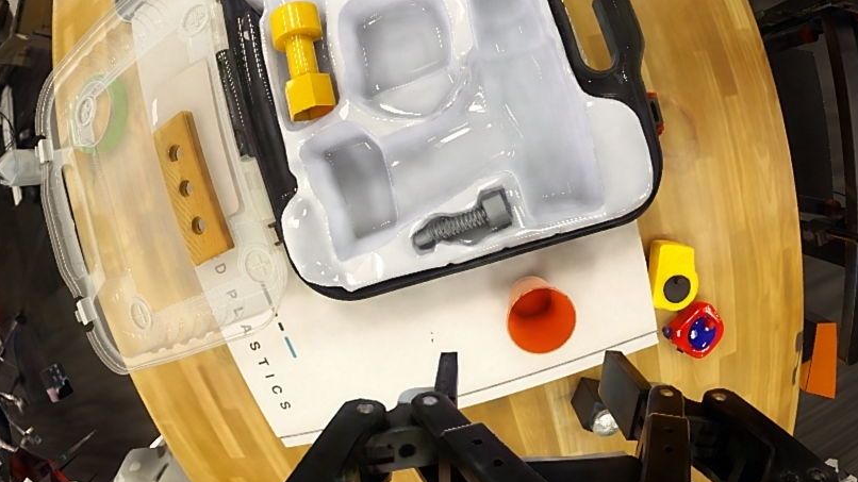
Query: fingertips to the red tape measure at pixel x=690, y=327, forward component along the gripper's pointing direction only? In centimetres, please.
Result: approximately 19.4cm
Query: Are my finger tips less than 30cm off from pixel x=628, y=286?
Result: yes
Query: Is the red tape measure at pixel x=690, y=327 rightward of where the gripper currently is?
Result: yes
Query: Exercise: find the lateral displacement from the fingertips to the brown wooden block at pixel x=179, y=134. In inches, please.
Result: 9.3in left
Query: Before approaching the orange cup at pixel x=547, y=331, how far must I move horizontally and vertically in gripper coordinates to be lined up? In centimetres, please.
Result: 2.5cm right, 1.4cm down
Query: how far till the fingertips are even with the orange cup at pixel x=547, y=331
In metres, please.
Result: approximately 0.081m
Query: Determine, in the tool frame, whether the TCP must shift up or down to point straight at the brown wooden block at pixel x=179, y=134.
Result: up
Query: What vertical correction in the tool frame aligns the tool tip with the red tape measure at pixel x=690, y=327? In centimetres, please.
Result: 5.6cm down
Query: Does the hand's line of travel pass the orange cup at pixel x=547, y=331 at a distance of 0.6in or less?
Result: no
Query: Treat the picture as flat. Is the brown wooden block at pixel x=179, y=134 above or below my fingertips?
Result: above
